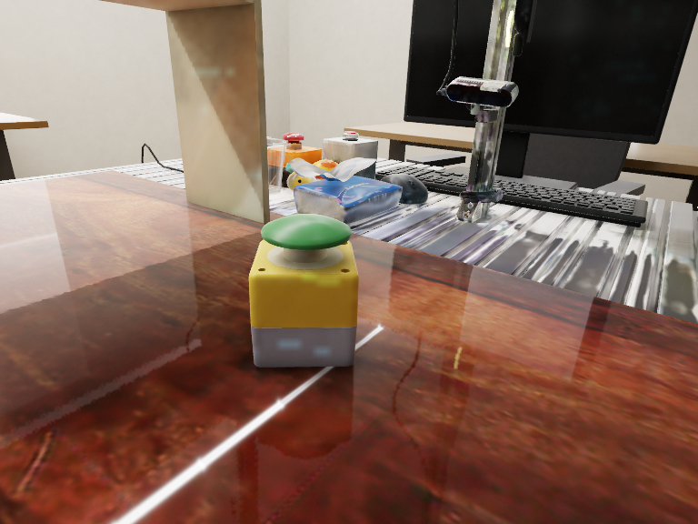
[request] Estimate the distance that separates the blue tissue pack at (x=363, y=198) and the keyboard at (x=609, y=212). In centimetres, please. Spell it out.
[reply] thirty-six centimetres
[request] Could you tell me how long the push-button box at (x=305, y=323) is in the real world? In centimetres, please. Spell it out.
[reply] ten centimetres
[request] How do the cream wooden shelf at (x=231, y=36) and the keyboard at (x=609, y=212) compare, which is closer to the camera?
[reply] the cream wooden shelf
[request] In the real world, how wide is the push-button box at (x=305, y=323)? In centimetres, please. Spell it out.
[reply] seven centimetres
